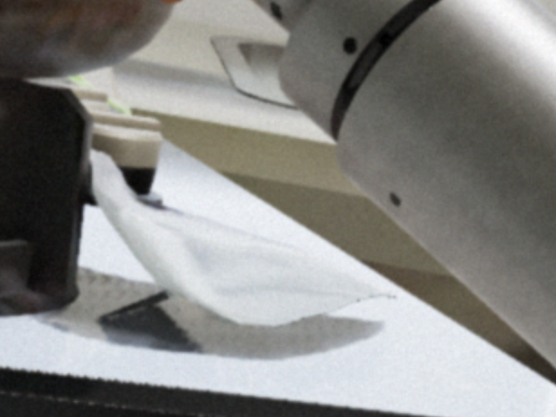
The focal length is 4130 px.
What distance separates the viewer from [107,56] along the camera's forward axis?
1.286 m

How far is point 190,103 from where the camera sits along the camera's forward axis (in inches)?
106.82

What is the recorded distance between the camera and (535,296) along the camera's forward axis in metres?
0.912

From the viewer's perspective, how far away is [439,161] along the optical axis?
3.025 ft

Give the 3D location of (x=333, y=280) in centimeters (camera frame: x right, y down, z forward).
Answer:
(1.8, 2.3, 133.0)

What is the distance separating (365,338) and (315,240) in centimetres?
18.6

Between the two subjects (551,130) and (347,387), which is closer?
(551,130)

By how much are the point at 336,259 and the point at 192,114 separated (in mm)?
1170

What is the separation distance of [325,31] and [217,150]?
1.704 metres

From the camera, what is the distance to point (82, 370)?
1.203 metres

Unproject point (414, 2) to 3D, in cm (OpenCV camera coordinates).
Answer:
(3.1, -4.7, 94.0)

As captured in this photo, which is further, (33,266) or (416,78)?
(33,266)

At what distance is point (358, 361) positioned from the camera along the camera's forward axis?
1.300 metres

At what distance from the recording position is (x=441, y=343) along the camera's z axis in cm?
136.1

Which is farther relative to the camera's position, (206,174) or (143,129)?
(206,174)

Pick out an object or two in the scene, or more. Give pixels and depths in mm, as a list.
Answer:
- white tissue (230, 289): 1280 mm

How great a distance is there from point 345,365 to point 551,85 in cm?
38.0

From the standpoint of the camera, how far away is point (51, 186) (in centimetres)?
128.3
